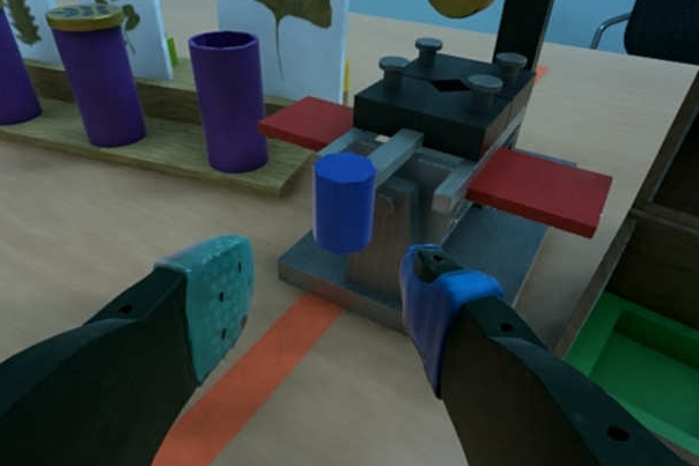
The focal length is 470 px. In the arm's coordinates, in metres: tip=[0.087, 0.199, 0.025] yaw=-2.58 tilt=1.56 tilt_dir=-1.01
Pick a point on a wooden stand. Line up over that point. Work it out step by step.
Wooden stand: pixel (46, 109)
Where the gripper would land: (327, 418)
Error right in the picture ≈ -0.222 m
Error up in the picture ≈ 0.234 m
Picture right, in the arm's axes = (cos(yaw), sin(yaw)) = (cos(-2.58), sin(-2.58)) = (-0.846, -0.533)
Picture up, in the arm's axes = (-sin(yaw), cos(yaw)) = (0.533, -0.846)
Move = error right × picture right + error up × picture up = -0.222 × (-0.846, -0.533) + 0.234 × (0.533, -0.846) = (0.313, -0.080) m
Goal = tip + move = (0.087, 0.199) + (0.313, -0.080) = (0.400, 0.119) m
Distance to move = √(0.313² + (-0.080)²) = 0.323 m
Lined up before the move (within 0.02 m)? 0.323 ≥ 0.02, so no
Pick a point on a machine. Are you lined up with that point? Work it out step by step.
Machine: pixel (444, 143)
Where the gripper would land: (327, 418)
Error right in the picture ≈ 0.035 m
Error up in the picture ≈ 0.057 m
Picture right, in the arm's axes = (cos(yaw), sin(yaw)) = (cos(-2.58), sin(-2.58)) = (-0.846, -0.533)
Picture up, in the arm's axes = (-sin(yaw), cos(yaw)) = (0.533, -0.846)
Move = error right × picture right + error up × picture up = 0.035 × (-0.846, -0.533) + 0.057 × (0.533, -0.846) = (0.001, -0.067) m
Goal = tip + move = (0.087, 0.199) + (0.001, -0.067) = (0.088, 0.132) m
Distance to move = √(0.001² + (-0.067)²) = 0.067 m
Lined up (within 0.02 m)? 0.067 ≥ 0.02, so no
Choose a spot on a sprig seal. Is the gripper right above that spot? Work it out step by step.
Sprig seal: pixel (59, 19)
Where the gripper would land: (327, 418)
Error right in the picture ≈ -0.155 m
Error up in the picture ≈ 0.176 m
Picture right, in the arm's axes = (cos(yaw), sin(yaw)) = (cos(-2.58), sin(-2.58)) = (-0.846, -0.533)
Picture up, in the arm's axes = (-sin(yaw), cos(yaw)) = (0.533, -0.846)
Move = error right × picture right + error up × picture up = -0.155 × (-0.846, -0.533) + 0.176 × (0.533, -0.846) = (0.225, -0.066) m
Goal = tip + move = (0.087, 0.199) + (0.225, -0.066) = (0.312, 0.133) m
Distance to move = √(0.225² + (-0.066)²) = 0.234 m
Lined up (within 0.02 m)? 0.234 ≥ 0.02, so no
